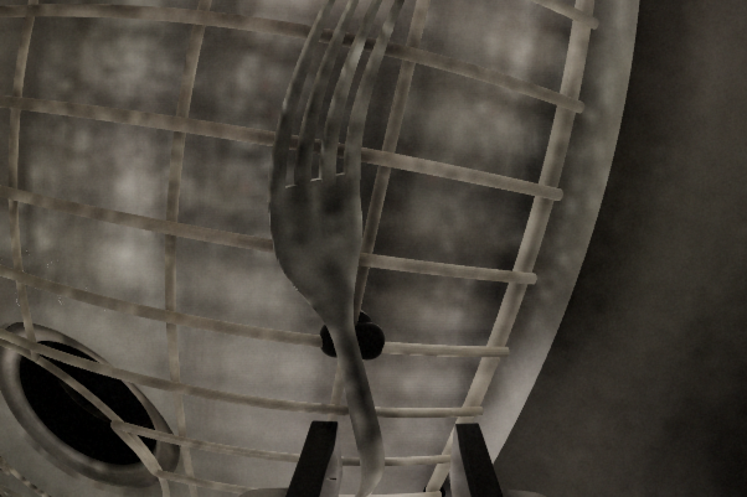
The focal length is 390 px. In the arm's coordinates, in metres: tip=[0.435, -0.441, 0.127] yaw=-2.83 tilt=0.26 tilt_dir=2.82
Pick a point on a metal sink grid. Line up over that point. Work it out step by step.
Metal sink grid: at (366, 334)
Where the gripper would land: (372, 363)
Error right in the image ≈ -0.005 m
Error up in the image ≈ 0.028 m
Image right, in the arm's axes = (cos(yaw), sin(yaw)) = (cos(-2.83), sin(-2.83)) = (-0.952, -0.307)
Image up, in the arm's axes = (-sin(yaw), cos(yaw)) = (0.307, -0.952)
Move = error right * image right + error up * image up = -0.005 * (-0.952, -0.307) + 0.028 * (0.307, -0.952) = (0.013, -0.025) m
New position = tip + move = (0.435, -0.441) + (0.013, -0.025) = (0.448, -0.466) m
Length of the move = sqrt(0.013^2 + (-0.025)^2) = 0.028 m
Lined up already (within 0.02 m)? 0.028 >= 0.02, so no
